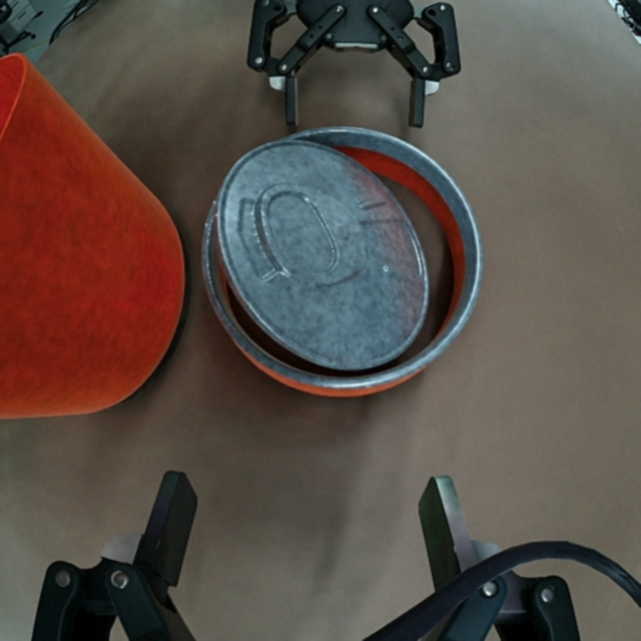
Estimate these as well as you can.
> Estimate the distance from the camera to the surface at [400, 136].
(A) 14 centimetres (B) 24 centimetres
B
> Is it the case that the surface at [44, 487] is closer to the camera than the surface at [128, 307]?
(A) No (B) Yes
A
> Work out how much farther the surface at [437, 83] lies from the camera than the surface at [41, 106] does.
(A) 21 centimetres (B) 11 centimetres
B
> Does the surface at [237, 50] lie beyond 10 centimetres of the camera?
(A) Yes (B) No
A
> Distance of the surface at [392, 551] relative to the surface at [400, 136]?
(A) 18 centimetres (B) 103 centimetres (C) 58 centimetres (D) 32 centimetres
D
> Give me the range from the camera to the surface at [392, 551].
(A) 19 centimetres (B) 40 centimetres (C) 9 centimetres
A
